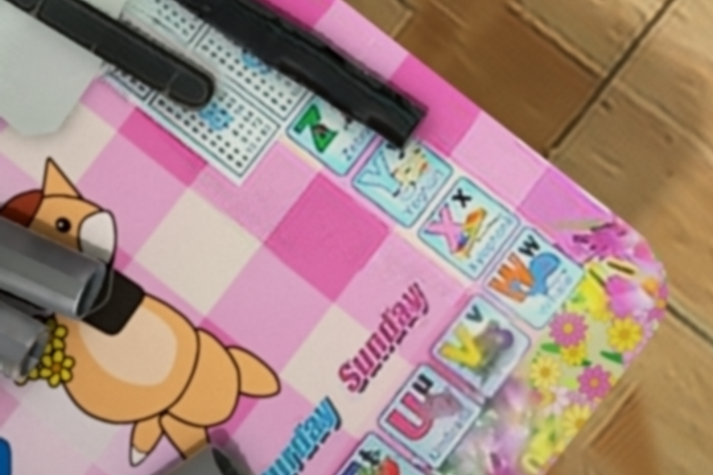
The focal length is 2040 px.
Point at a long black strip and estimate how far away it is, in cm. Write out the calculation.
Location: (56, 13)
Edge pixels: (89, 51), (110, 17)
Size in the image = sqrt((110 - 89)**2 + (51 - 17)**2) = 40 px
Actual size ~ 1.8 cm
Distance from the camera = focal length * actual size / size in the image = 2040 * 1.8 / 40 = 91.8 cm
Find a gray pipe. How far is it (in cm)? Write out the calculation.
Location: (32, 280)
Edge pixels: (28, 300), (55, 241)
Size in the image = sqrt((55 - 28)**2 + (300 - 241)**2) = 65 px
Actual size ~ 2.8 cm
Distance from the camera = focal length * actual size / size in the image = 2040 * 2.8 / 65 = 87.9 cm
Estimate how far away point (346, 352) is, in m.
0.893
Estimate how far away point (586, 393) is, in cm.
88.1
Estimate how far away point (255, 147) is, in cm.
91.0
